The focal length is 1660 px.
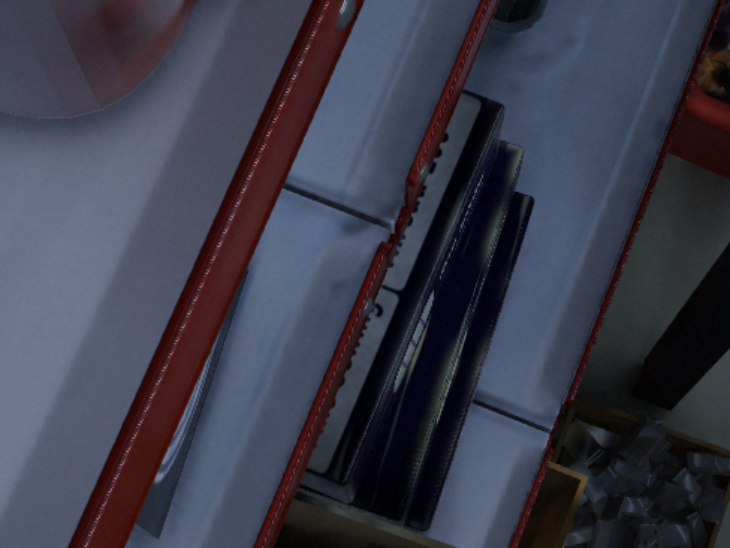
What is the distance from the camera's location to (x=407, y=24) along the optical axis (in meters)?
0.732

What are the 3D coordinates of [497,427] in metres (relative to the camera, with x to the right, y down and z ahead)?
(0.080, 0.093, 1.008)

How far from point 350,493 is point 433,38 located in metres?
0.229

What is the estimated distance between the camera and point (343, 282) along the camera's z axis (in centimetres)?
70.4

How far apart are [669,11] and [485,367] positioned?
26.4cm

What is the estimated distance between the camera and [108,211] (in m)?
0.377

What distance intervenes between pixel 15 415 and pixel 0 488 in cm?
1.6

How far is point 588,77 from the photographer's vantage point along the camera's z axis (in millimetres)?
1062

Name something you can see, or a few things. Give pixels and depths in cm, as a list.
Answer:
- thread box (328, 490): 82.0 cm

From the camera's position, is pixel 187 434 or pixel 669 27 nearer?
pixel 187 434

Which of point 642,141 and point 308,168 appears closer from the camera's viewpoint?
point 308,168

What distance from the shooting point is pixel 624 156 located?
3.440 feet

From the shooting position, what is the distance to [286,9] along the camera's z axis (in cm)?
38.8

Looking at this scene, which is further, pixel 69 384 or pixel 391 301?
pixel 391 301

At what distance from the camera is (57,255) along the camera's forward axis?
375 millimetres

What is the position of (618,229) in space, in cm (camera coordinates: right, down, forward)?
(15.8, -2.8, 103.7)

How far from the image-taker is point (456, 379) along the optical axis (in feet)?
3.079

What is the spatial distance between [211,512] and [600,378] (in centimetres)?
106.8
